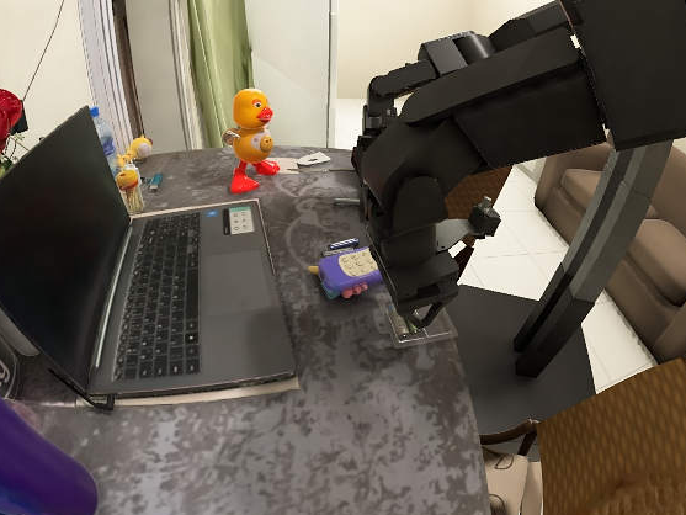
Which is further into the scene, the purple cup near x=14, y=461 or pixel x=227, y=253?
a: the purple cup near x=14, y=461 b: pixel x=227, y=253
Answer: b
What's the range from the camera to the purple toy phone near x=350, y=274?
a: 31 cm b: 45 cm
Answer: b
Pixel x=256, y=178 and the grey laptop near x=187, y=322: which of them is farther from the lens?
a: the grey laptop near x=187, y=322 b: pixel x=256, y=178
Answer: b
